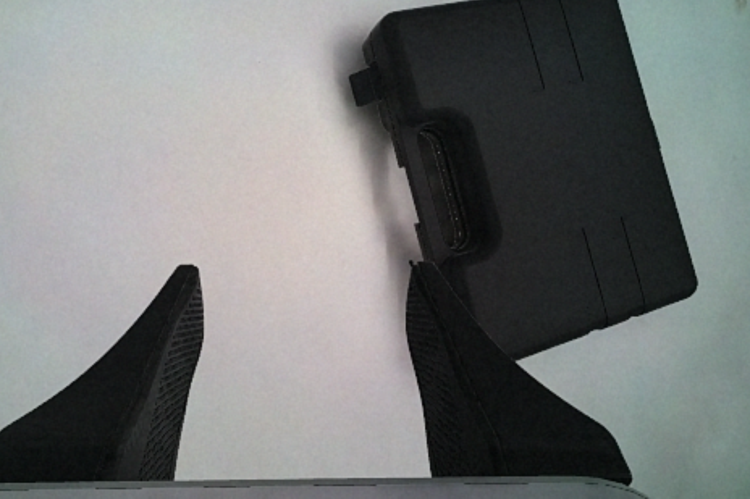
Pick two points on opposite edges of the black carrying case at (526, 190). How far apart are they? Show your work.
Actual span ≈ 26.1 cm
Edges: (471, 0), (570, 340)
Span in the image = sqrt((570 - 471)^2 + (340 - 0)^2) = 354 px
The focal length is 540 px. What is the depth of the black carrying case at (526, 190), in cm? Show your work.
Depth = focal length * actual span / span in the image = 540 * 26.1 / 354 = 39.8 cm
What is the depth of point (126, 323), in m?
0.375
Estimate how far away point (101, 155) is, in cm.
38.2
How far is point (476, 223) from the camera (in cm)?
40.6
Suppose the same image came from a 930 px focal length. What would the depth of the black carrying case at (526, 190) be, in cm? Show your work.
Depth = focal length * actual span / span in the image = 930 * 26.1 / 354 = 68.6 cm
